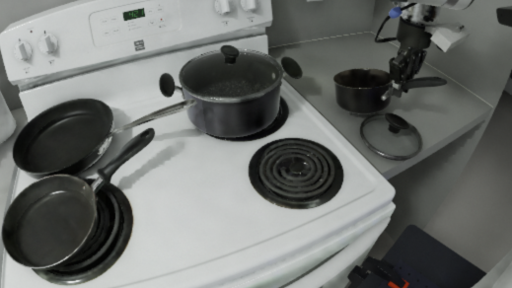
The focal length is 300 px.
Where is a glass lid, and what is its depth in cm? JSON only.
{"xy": [241, 82], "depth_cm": 58.1}
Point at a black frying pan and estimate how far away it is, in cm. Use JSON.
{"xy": [67, 133], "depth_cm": 62.7}
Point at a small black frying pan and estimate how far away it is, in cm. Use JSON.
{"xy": [50, 226], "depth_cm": 41.7}
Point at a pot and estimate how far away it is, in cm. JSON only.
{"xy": [251, 111], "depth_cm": 59.1}
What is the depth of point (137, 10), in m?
0.666
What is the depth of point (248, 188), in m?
0.533
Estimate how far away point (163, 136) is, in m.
0.652
